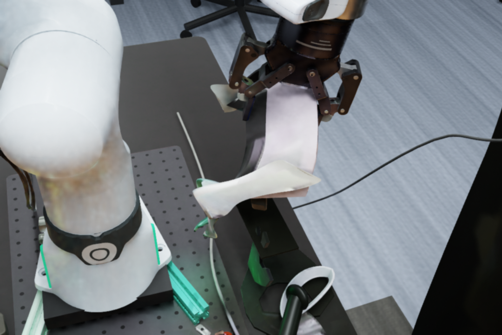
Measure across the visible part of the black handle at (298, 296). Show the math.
Actual size ≈ 4.9 cm
Edges: (285, 287), (311, 306)
Size in pixels = √((311 - 285)² + (306 - 287)²) = 32 px
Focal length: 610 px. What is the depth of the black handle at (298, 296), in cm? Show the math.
Depth = focal length · actual size / size in pixels = 610 · 4.9 / 32 = 93.4 cm
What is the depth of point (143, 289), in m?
0.852
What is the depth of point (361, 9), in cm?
61.7
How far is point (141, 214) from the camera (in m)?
0.811
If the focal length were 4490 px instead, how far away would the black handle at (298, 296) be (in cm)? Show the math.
Depth = focal length · actual size / size in pixels = 4490 · 4.9 / 32 = 687.5 cm
